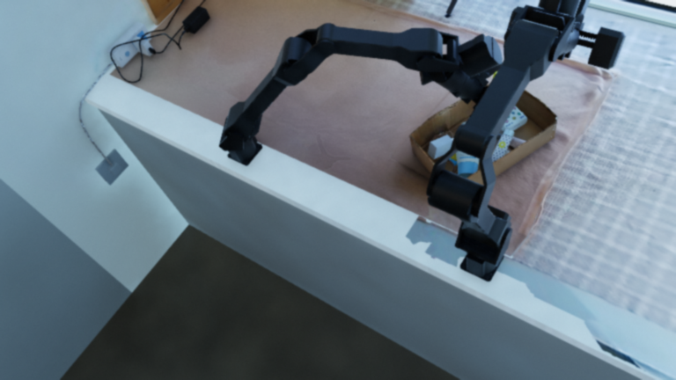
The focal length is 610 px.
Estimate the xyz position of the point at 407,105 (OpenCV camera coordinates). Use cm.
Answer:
(16.7, -20.3, 145.5)

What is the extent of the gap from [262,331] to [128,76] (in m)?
0.909

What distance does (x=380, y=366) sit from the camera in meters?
1.873

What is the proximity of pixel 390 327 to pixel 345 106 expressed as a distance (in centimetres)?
69.9

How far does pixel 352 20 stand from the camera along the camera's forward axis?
165.7 centimetres

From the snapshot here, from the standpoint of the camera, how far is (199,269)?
219.2 cm

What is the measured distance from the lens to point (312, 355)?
193.4cm

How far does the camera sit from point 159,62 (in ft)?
5.638

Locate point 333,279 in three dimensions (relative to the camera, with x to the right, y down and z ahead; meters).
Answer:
(-0.014, 0.256, 1.746)

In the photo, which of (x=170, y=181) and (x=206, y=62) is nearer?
(x=206, y=62)

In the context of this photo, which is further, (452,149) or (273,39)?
(273,39)

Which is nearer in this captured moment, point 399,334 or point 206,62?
point 206,62

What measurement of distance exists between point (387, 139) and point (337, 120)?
14.2 centimetres

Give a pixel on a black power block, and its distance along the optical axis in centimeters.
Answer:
[190,21], 173.1 centimeters

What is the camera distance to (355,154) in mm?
1405

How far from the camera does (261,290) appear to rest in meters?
2.096

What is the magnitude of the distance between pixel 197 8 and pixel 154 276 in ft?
3.248

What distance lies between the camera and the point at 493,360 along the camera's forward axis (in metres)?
1.484
